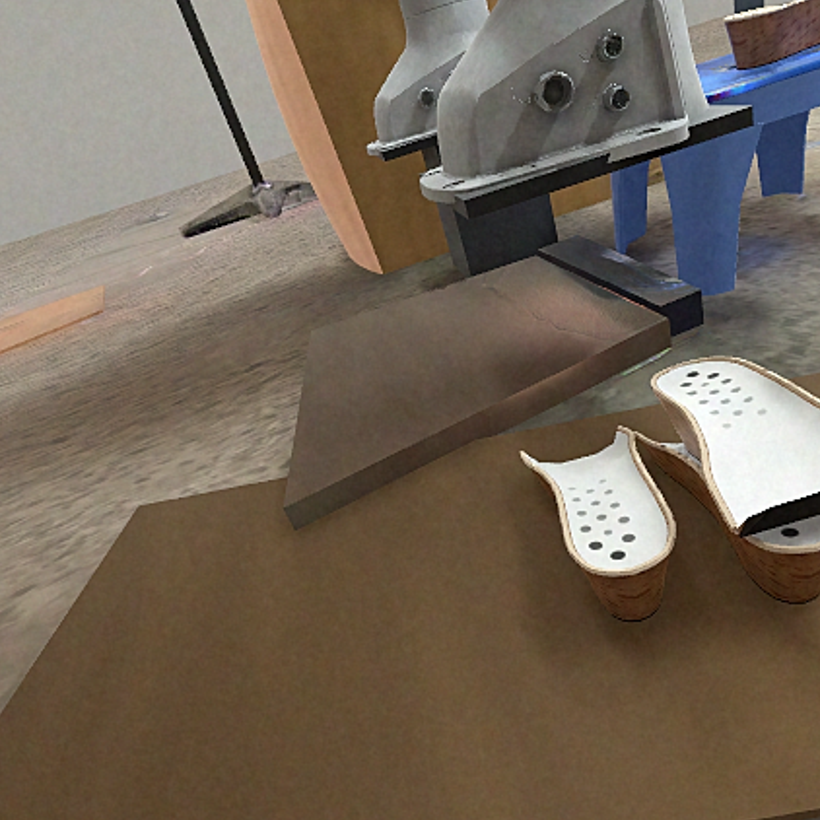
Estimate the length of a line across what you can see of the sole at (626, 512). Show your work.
Actual size ≈ 6.1 cm
Endpoints: (565, 544), (662, 495)
Size in pixels = √((662 - 565)² + (544 - 495)²) = 109 px
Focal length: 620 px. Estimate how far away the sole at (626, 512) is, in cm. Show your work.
Depth = focal length × actual size / size in pixels = 620 × 6.1 / 109 = 34.7 cm
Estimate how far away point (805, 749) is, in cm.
26.1
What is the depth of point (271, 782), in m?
0.312
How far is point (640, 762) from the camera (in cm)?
27.3
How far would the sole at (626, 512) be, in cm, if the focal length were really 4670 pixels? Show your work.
Depth = focal length × actual size / size in pixels = 4670 × 6.1 / 109 = 261.3 cm
